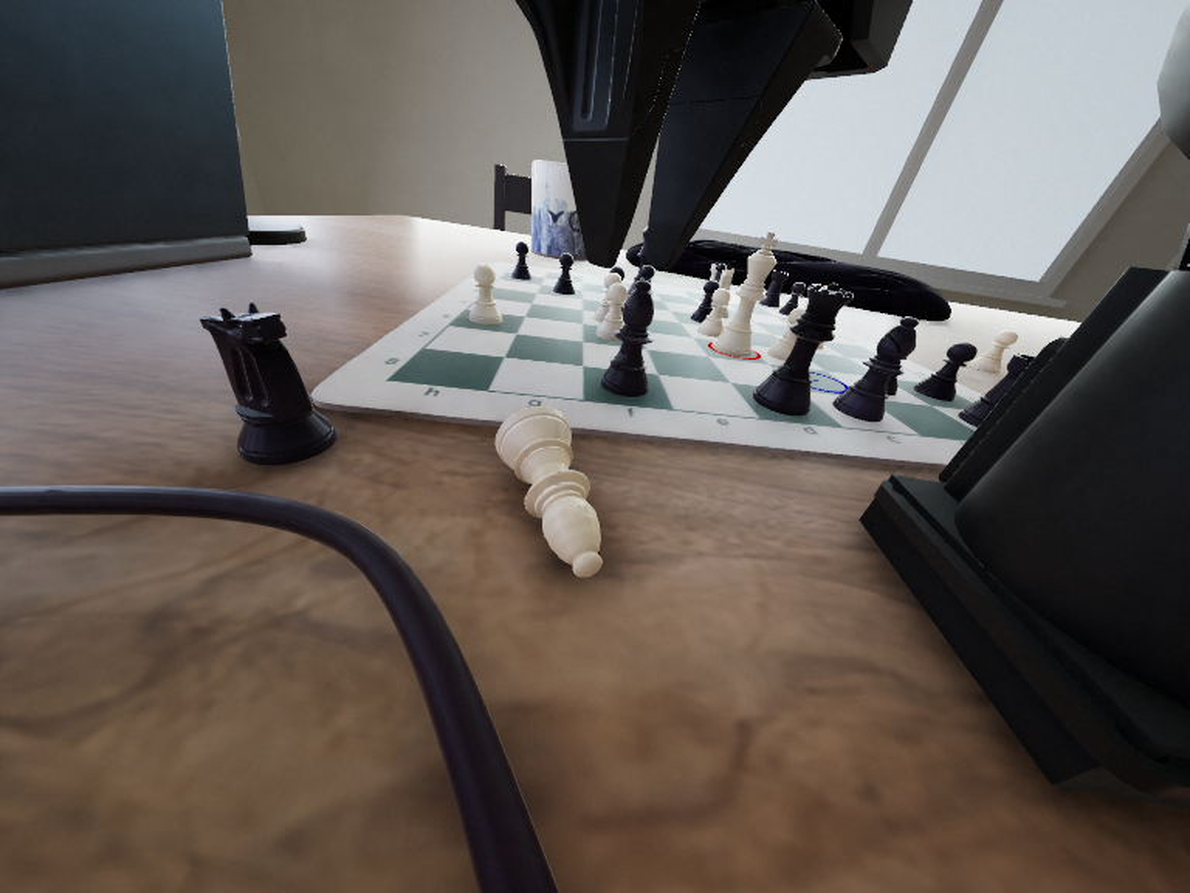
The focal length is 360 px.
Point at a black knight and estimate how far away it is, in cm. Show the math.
Pixel: (292, 411)
Endpoints: (248, 305), (293, 463)
Apparent size = sqrt((293 - 248)^2 + (463 - 305)^2) = 164 px
Actual size: about 4.0 cm
Distance = focal length * actual size / apparent size = 360 * 4.0 / 164 = 8.8 cm
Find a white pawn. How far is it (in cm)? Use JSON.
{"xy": [482, 276], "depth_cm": 20.6}
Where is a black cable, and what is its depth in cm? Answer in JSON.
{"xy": [487, 820], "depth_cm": 2.5}
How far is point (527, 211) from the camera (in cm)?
120.1
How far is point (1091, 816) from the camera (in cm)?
5.8
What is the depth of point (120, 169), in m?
0.20
